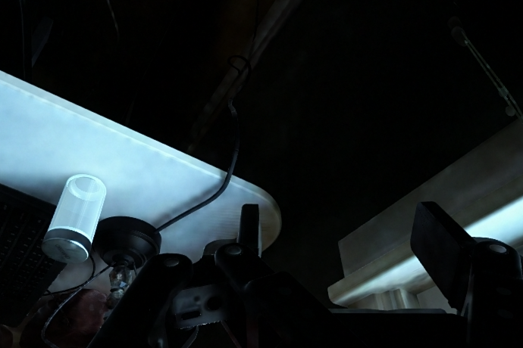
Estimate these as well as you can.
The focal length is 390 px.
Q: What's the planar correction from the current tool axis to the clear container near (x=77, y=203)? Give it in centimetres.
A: left by 21.5cm, down by 8.4cm
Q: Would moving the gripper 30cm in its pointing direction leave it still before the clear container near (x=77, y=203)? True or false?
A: false
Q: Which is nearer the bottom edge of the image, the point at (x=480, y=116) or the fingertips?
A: the fingertips
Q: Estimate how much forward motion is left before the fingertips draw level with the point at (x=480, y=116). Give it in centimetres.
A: about 23.7cm
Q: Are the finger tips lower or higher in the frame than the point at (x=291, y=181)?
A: lower
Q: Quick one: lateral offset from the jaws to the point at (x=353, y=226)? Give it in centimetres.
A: right by 8.7cm
